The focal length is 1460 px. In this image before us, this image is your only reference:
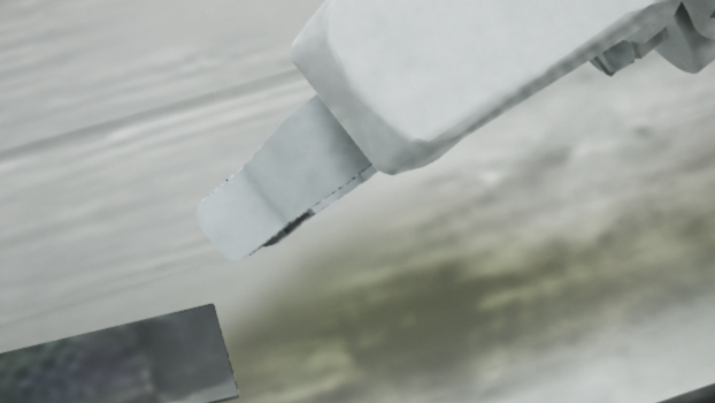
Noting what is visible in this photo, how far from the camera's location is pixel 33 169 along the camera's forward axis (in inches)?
55.54

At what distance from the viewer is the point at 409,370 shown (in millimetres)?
1326

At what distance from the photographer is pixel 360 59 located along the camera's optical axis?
0.290 m

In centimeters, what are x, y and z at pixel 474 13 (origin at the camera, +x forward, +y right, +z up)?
(28.9, 2.3, 3.7)

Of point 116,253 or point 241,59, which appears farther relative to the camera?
point 241,59

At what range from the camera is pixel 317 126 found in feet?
1.136

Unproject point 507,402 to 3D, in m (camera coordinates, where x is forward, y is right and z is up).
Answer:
(1.315, 0.135, -0.181)

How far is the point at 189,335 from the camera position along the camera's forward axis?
1234 mm

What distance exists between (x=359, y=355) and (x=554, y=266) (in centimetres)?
20.8

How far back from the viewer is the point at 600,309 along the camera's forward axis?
1.364 meters

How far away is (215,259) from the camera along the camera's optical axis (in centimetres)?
137.2

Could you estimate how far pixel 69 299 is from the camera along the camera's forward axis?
1345 mm

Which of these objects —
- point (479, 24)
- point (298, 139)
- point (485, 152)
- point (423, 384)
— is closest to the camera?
point (479, 24)

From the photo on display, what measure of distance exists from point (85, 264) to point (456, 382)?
363 millimetres

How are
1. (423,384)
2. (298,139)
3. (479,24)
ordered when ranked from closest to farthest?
(479,24), (298,139), (423,384)

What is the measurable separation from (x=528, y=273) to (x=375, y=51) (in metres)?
1.105

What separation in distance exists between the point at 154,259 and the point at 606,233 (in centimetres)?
43.2

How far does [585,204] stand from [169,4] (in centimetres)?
47.5

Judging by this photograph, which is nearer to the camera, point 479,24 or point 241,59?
point 479,24

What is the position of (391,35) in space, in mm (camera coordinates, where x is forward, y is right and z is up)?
(289, 7, 33)

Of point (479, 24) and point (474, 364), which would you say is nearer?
point (479, 24)

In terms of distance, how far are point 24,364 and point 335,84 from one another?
3.194 feet

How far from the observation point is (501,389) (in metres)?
1.321
